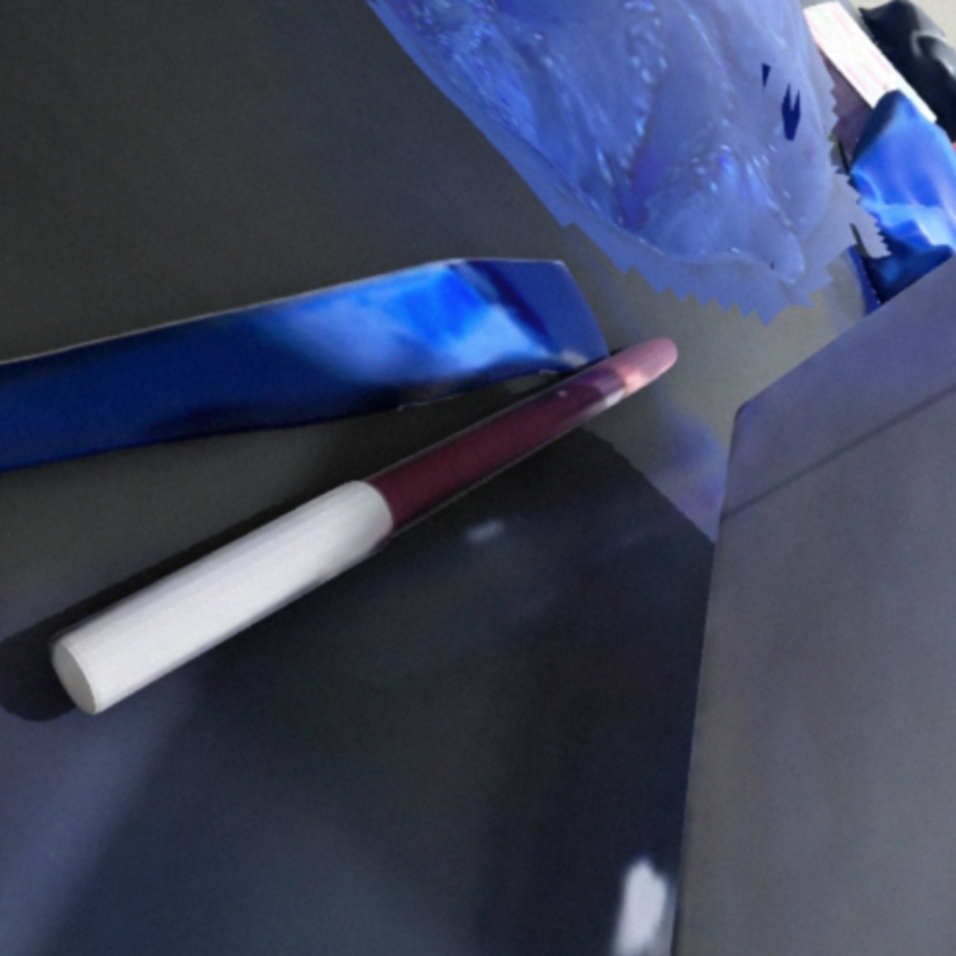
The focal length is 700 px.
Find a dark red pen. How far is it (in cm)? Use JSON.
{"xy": [460, 456], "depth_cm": 11.9}
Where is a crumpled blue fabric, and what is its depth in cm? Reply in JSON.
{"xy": [685, 53], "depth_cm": 17.4}
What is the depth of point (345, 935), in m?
0.090
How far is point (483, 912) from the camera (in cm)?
10.2
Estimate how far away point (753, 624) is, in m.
0.107
